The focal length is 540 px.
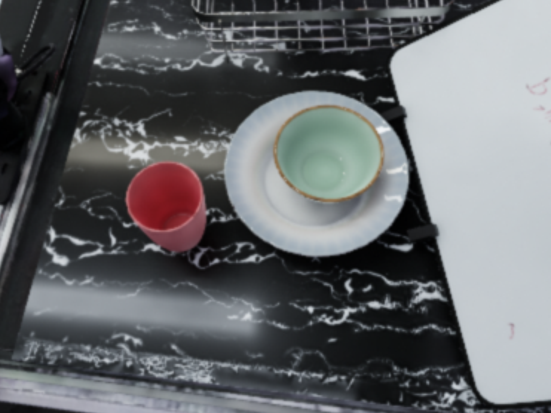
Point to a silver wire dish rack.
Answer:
(372, 14)

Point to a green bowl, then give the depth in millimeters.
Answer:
[351,144], 641 millimeters

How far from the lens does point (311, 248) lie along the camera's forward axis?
23.02 inches

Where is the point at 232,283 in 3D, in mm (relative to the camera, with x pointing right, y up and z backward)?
(-49, -87, -609)

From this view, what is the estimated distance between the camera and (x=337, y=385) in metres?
0.57

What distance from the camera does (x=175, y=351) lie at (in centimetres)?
58.0

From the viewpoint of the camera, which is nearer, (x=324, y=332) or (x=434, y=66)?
(x=324, y=332)

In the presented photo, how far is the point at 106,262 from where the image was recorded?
2.026ft

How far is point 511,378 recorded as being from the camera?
0.55m

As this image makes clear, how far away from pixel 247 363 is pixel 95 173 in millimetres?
299

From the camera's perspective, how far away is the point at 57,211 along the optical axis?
2.104 ft

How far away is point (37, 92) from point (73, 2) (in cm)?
16.5

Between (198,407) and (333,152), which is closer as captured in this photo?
(198,407)

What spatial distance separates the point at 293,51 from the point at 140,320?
0.39 m

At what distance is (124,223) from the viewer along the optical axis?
2.087 ft

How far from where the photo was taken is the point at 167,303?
60.0cm

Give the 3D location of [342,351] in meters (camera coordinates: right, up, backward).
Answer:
(0.071, -0.155, -0.582)

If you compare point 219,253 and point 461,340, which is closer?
point 461,340

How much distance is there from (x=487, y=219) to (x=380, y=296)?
13.9cm
